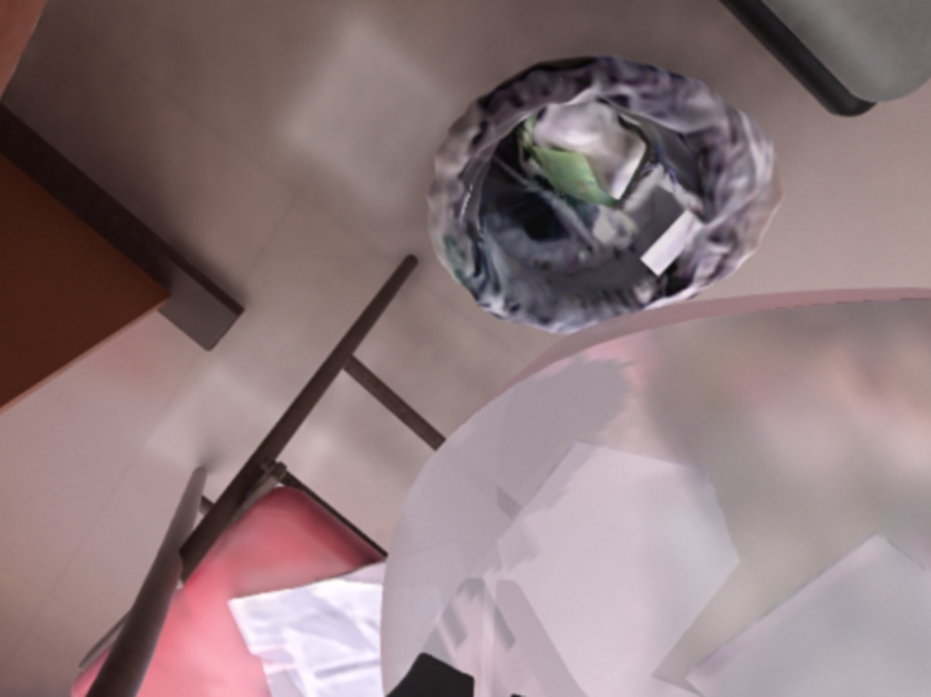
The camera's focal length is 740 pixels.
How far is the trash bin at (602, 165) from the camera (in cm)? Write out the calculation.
Physical size ~ 30.3 cm
Opposite edges: (430, 233), (768, 135)
Apparent size = sqrt((768 - 430)**2 + (233 - 135)**2) = 352 px
Distance = focal length * physical size / apparent size = 740 * 30.3 / 352 = 63.7 cm
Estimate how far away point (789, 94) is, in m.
0.82
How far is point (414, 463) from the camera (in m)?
1.05
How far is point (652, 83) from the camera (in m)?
0.61
